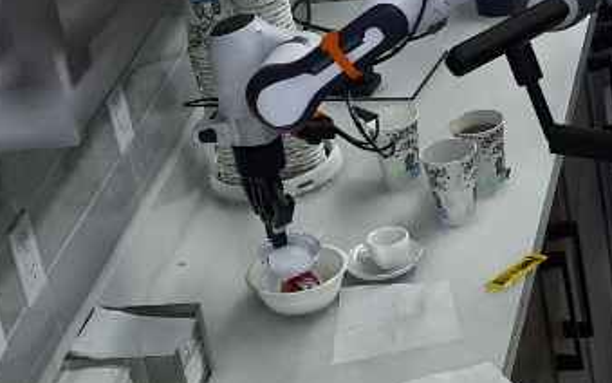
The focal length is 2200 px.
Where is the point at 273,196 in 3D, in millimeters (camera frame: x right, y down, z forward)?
(-47, 7, 3201)

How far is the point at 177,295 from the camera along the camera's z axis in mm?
3386

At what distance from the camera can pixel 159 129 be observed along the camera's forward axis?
3.57 m

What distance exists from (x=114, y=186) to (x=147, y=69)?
0.26 meters

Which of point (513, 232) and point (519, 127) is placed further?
point (519, 127)

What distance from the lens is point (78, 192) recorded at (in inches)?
126.39

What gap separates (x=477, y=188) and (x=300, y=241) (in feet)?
1.20

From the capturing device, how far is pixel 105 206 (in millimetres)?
3312

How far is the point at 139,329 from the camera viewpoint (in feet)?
10.21

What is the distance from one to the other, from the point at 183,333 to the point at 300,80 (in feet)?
1.30

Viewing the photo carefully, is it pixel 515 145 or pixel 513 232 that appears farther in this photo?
pixel 515 145

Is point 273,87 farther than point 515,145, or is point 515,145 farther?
point 515,145

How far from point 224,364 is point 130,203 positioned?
0.37m

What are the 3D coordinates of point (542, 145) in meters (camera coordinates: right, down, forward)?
(0.389, -0.076, 3.614)

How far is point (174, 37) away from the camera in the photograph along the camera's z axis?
12.043 ft

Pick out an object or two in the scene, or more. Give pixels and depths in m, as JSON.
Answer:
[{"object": "white napkin", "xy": [361, 311], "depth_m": 3.232}, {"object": "grey napkin holder", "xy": [172, 378], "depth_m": 3.018}]

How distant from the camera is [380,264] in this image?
130.28 inches

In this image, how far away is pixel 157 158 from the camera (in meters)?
3.55
